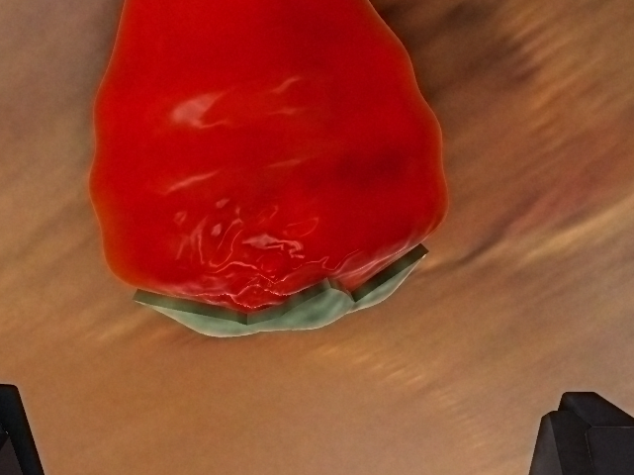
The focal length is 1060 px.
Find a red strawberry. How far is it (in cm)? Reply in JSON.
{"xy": [267, 212], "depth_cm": 10.1}
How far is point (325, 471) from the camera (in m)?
0.20
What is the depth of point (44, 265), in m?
0.16
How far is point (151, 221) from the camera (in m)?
0.10
